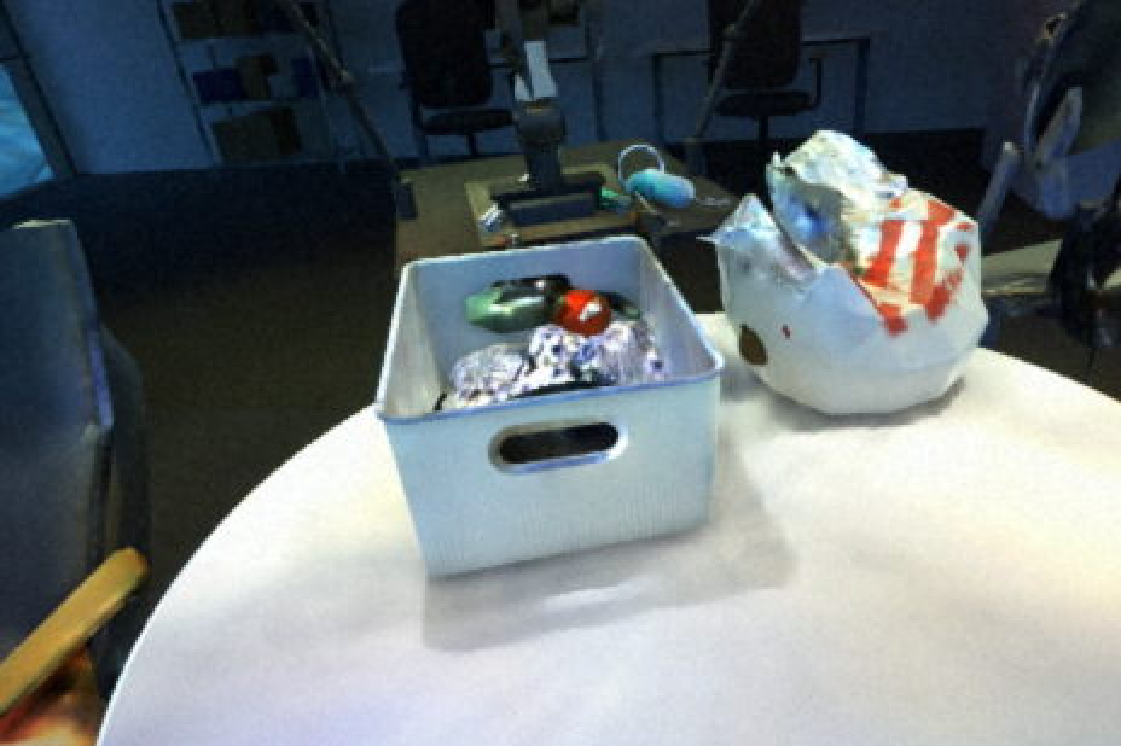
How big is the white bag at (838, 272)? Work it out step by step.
Actual size ≈ 30.9 cm
Opposite edges: (753, 195), (956, 380)
Size in the image = sqrt((956 - 753)^2 + (380 - 195)^2) = 275 px
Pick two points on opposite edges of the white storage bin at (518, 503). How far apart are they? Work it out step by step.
Actual size ≈ 29.0 cm
Opposite edges: (384, 426), (724, 362)
Size in the image = sqrt((724 - 384)^2 + (426 - 362)^2) = 346 px
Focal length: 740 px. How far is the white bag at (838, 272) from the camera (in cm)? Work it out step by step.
Distance from the camera = focal length * actual size / size in the image = 740 * 30.9 / 275 = 83.1 cm
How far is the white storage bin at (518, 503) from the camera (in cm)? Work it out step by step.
Distance from the camera = focal length * actual size / size in the image = 740 * 29.0 / 346 = 62.0 cm
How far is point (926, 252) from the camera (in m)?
0.840
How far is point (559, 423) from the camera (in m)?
0.613
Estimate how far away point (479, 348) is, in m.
0.965
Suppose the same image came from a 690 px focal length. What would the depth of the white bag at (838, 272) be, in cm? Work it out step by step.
Distance from the camera = focal length * actual size / size in the image = 690 * 30.9 / 275 = 77.5 cm
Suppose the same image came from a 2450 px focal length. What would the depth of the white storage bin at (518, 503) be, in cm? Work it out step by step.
Distance from the camera = focal length * actual size / size in the image = 2450 * 29.0 / 346 = 205.3 cm
